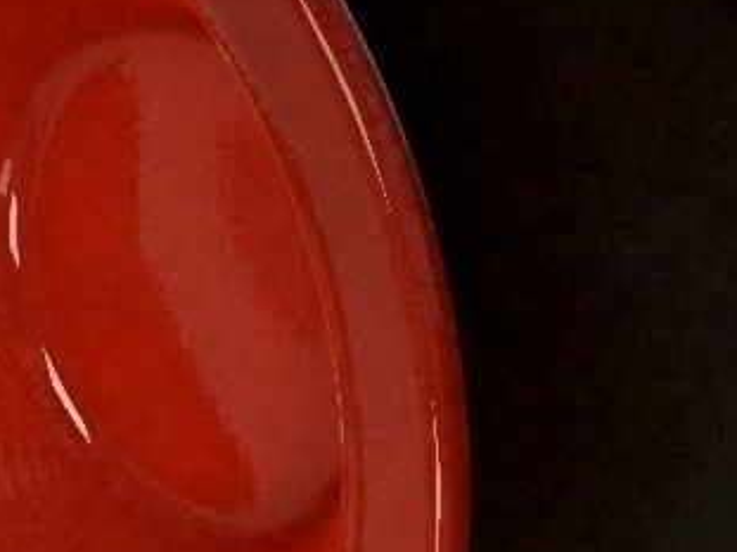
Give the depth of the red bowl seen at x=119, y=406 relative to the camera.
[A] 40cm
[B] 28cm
B

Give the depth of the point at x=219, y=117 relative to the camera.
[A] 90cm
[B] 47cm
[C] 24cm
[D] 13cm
C

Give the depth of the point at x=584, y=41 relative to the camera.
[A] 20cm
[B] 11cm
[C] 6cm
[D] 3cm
A

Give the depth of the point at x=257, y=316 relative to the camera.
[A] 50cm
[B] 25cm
B

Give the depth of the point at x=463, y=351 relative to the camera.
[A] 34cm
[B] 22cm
B

